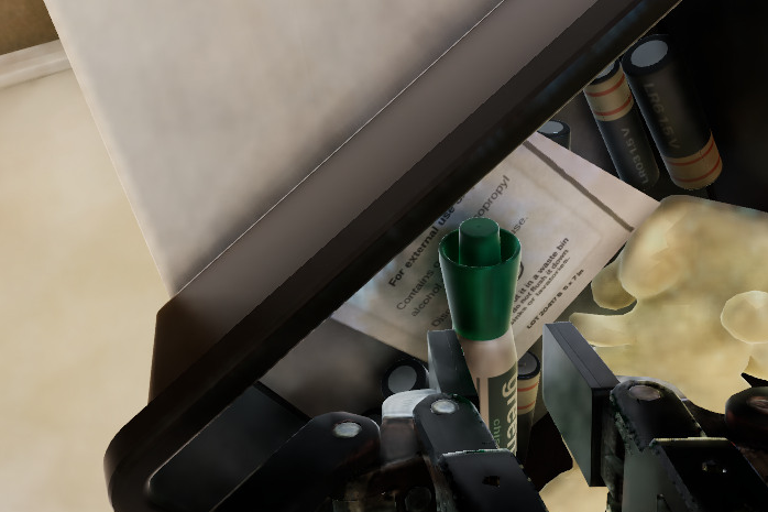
[request] the 3d offset from hand to the battery at 646,67 in hand frame
[reply] Go 3.5 centimetres to the right, 7.2 centimetres up and 1.4 centimetres forward.
[request] Would the hand remain short of the spot at pixel 743,127 following a 7 centimetres forward move along its axis? (Y/N)
[reply] N
[request] I need to line up with the spot at pixel 758,56. How far sideways?
[reply] Probably 6.0 centimetres to the right.
